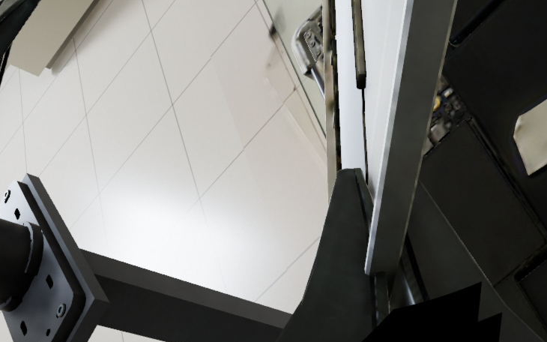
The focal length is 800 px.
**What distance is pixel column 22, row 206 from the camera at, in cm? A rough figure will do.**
66

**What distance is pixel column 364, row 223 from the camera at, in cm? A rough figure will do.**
10

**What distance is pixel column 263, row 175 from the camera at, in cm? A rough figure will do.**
192

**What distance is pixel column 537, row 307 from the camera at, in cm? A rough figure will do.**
28

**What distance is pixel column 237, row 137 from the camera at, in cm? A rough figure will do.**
206

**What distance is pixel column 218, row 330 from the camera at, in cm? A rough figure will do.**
72

